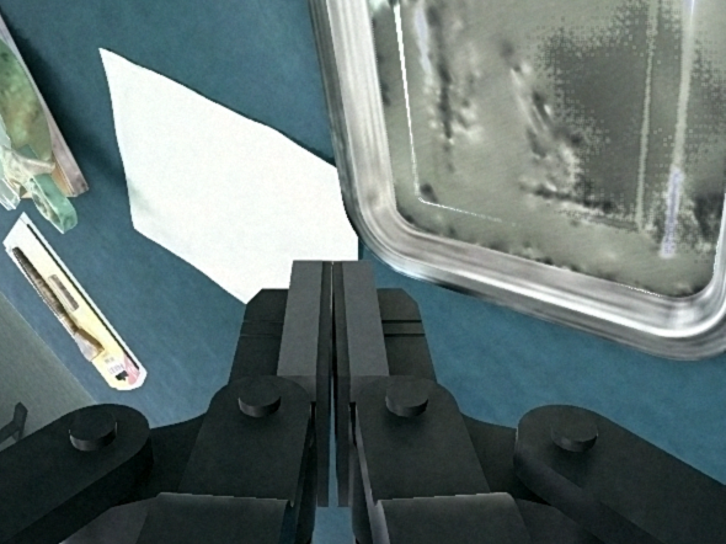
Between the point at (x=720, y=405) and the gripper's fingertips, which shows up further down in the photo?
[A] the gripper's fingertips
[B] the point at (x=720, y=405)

B

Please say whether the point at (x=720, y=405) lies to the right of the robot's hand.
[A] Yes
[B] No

A

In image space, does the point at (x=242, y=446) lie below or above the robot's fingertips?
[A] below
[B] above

A

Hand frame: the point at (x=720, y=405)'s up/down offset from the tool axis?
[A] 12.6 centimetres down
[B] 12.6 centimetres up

A

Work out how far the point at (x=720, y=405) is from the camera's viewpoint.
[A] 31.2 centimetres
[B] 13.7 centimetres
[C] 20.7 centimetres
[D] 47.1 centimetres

A

